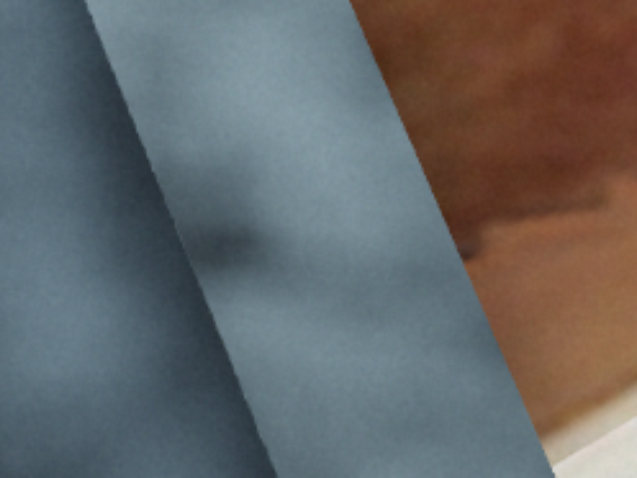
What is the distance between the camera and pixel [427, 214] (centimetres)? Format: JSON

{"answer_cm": 55.5}

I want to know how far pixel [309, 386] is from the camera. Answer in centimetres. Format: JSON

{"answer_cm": 54.1}

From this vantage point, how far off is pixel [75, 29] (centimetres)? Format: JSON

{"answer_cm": 56.7}

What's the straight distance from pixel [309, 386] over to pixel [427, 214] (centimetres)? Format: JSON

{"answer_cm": 2.4}

